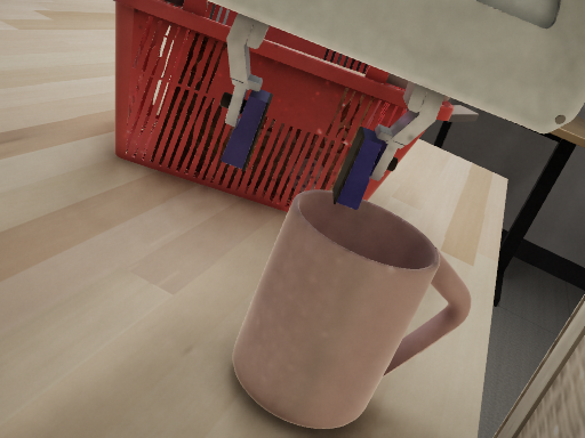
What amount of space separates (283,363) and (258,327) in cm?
2.2

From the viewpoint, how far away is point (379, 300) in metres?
0.286

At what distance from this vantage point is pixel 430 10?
25.4cm

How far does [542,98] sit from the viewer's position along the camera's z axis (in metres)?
0.265

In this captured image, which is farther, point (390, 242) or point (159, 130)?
point (159, 130)

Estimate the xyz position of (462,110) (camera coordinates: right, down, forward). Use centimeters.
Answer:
(54.1, -34.8, 205.9)

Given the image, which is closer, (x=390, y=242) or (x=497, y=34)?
(x=497, y=34)

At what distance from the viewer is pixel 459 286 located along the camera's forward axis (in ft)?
1.085

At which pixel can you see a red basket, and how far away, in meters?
[285,69], 0.482 meters

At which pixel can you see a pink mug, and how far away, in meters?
(313, 372), 0.300 meters

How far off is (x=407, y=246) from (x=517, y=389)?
189.2 centimetres

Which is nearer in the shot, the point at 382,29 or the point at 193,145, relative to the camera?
the point at 382,29

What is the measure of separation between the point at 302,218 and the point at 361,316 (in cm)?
5.1

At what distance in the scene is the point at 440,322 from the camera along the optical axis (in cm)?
34.5

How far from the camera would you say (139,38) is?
0.472 m

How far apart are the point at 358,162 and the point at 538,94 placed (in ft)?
0.262

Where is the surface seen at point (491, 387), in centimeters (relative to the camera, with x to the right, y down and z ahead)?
(61.6, 52.1, 199.4)

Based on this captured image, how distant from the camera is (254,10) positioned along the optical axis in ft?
0.845

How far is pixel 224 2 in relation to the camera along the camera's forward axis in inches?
10.13
